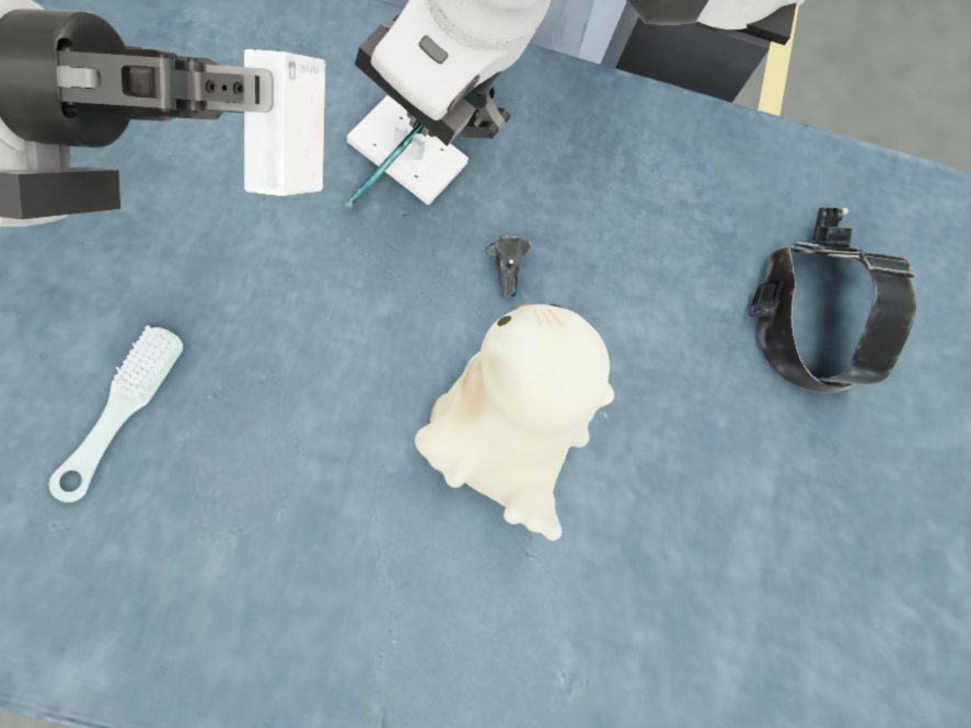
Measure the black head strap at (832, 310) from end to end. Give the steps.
True size ≈ 13.9 cm
Opposite edges: (778, 374), (882, 254)
Apparent size = sqrt((882 - 778)^2 + (374 - 254)^2) = 159 px
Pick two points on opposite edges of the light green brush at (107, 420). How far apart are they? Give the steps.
True size ≈ 16.4 cm
Opposite edges: (56, 497), (168, 330)
Apparent size = sqrt((168 - 56)^2 + (497 - 330)^2) = 201 px
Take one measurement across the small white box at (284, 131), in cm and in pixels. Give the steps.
True size ≈ 7.2 cm
Opposite edges: (284, 51), (284, 195)
Apparent size = 195 - 51 = 144 px
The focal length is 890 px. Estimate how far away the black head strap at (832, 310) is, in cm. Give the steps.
Depth = focal length * true size / apparent size = 890 * 13.9 / 159 = 77.8 cm
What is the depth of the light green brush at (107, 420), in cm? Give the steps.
Depth = focal length * true size / apparent size = 890 * 16.4 / 201 = 72.6 cm
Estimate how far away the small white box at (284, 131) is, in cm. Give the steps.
Depth = focal length * true size / apparent size = 890 * 7.2 / 144 = 44.5 cm
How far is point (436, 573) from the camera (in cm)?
74.5
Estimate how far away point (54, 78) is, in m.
0.48
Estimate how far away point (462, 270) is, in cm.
81.8
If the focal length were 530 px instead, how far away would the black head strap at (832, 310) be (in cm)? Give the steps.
Depth = focal length * true size / apparent size = 530 * 13.9 / 159 = 46.3 cm
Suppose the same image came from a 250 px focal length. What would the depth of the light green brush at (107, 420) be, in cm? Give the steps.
Depth = focal length * true size / apparent size = 250 * 16.4 / 201 = 20.4 cm
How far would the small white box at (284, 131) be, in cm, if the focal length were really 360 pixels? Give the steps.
Depth = focal length * true size / apparent size = 360 * 7.2 / 144 = 18.0 cm
